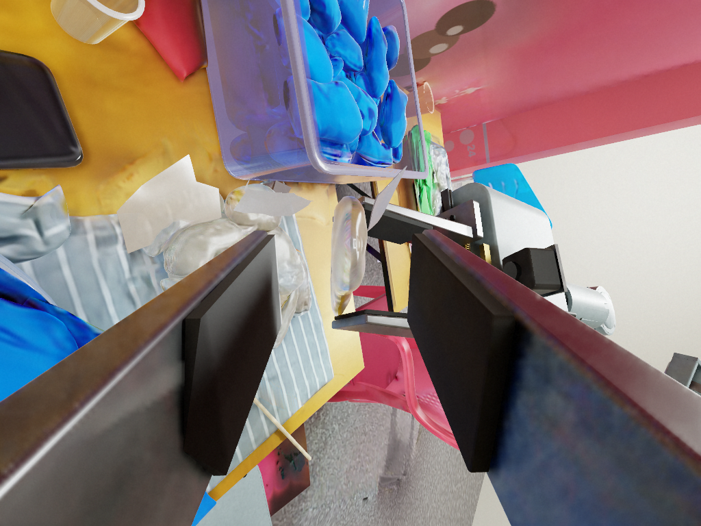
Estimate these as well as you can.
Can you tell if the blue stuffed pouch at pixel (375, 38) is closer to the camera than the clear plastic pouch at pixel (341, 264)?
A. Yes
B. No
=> B. No
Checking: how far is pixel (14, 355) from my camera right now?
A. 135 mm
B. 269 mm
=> A. 135 mm
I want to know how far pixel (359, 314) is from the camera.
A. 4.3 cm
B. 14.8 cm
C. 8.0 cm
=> B. 14.8 cm
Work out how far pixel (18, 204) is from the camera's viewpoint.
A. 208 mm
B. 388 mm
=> A. 208 mm
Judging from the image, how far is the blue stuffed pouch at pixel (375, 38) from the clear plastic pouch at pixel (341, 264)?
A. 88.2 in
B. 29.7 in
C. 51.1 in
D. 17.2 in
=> D. 17.2 in
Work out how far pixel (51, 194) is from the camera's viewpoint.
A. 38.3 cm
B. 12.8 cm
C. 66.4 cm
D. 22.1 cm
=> D. 22.1 cm
